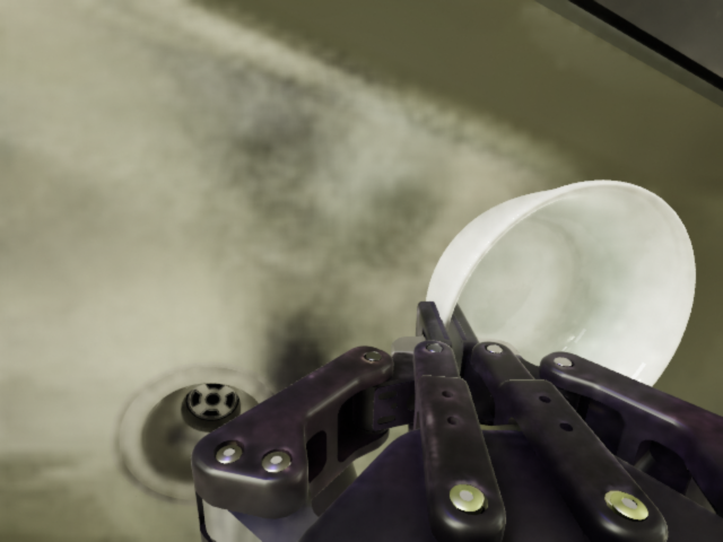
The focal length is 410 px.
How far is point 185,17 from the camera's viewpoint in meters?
0.208

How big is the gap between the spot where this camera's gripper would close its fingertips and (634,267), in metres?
0.100

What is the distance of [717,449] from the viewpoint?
86 millimetres

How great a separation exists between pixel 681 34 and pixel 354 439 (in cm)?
15.4

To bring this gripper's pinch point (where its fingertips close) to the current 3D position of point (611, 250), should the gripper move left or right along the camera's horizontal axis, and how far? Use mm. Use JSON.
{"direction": "right", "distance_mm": 88}

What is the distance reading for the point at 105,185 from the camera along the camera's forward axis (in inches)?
9.01

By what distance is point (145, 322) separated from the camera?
0.260 meters

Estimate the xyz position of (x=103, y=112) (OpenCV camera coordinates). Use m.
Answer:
(-0.135, -0.083, 0.217)

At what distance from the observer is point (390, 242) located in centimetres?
27.9

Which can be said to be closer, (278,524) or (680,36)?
(278,524)

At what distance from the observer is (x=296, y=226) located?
261 millimetres

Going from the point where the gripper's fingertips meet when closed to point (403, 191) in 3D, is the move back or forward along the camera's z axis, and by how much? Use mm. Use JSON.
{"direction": "forward", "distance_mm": 99}

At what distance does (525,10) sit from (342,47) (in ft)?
0.363

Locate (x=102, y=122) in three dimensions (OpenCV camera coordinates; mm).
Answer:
(-137, -78, 219)

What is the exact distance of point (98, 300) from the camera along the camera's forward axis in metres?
0.249

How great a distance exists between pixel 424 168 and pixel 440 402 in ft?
0.661

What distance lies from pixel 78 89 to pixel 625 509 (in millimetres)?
270

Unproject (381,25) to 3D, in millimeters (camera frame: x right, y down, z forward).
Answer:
(8, -105, 178)

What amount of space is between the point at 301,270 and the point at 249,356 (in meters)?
0.071

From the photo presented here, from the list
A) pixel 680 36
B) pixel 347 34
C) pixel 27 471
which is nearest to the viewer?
pixel 680 36

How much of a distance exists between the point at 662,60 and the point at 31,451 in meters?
0.382

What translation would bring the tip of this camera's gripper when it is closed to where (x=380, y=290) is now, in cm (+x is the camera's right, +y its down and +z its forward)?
(-1.7, -0.8, 12.0)

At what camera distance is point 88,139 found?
8.65 inches

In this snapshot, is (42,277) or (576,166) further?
(576,166)

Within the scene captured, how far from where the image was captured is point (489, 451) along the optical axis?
0.087m

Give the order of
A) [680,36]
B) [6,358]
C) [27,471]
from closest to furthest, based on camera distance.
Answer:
[680,36], [6,358], [27,471]

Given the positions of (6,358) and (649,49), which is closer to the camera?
(649,49)
